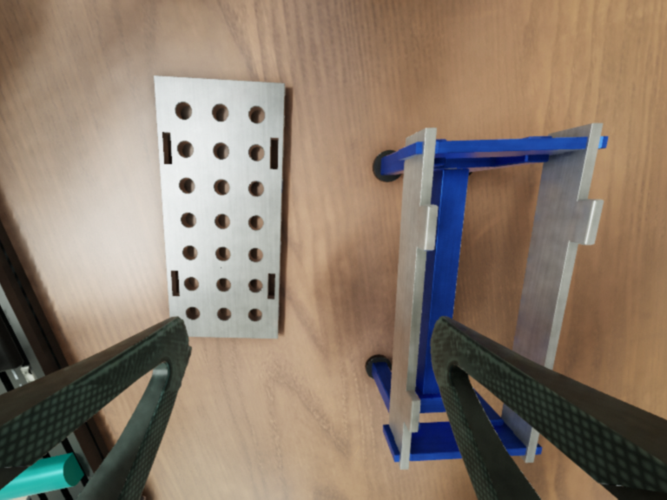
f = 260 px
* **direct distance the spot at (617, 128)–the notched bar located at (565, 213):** 14.3 cm
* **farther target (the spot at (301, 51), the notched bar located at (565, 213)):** the spot at (301, 51)
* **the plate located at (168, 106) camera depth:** 15.5 cm
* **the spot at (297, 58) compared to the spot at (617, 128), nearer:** the spot at (297, 58)
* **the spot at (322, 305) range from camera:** 21.1 cm
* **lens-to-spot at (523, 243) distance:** 23.0 cm
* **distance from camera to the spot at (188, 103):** 15.7 cm
